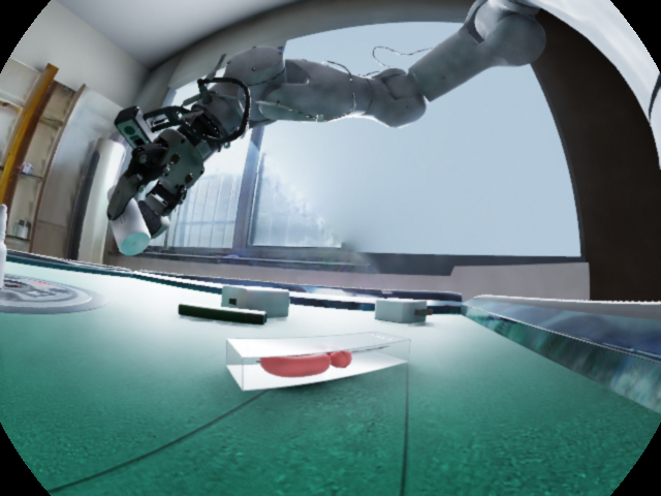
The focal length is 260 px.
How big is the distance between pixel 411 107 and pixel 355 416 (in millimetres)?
510

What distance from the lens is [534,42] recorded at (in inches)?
9.04

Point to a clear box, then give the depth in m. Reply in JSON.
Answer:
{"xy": [289, 363], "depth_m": 0.088}

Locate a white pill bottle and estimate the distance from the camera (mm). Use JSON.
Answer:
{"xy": [128, 237], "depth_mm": 204}

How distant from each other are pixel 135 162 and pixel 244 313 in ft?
0.615

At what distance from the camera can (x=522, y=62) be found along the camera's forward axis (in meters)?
0.281

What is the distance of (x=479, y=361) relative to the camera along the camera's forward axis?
0.118m

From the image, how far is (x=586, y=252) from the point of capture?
74.2 cm

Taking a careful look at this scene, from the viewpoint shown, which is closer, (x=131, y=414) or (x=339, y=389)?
(x=131, y=414)

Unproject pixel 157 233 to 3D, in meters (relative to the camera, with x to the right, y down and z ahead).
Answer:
(-0.200, -0.017, 0.252)

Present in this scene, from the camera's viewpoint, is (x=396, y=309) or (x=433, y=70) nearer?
(x=396, y=309)

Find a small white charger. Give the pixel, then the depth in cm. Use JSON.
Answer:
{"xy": [418, 312], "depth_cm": 27.3}

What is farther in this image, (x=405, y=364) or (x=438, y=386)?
(x=405, y=364)

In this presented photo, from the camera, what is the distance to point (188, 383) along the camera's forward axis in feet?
0.240

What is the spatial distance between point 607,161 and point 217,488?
5.590ft

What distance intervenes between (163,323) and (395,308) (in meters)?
0.232

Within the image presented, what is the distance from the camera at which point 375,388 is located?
9.0cm

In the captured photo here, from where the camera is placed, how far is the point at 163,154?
218mm

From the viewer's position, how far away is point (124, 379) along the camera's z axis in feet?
0.197

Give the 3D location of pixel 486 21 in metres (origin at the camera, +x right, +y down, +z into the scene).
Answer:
(0.264, -0.382, 0.255)

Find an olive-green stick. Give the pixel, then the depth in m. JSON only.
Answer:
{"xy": [259, 319], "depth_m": 0.207}
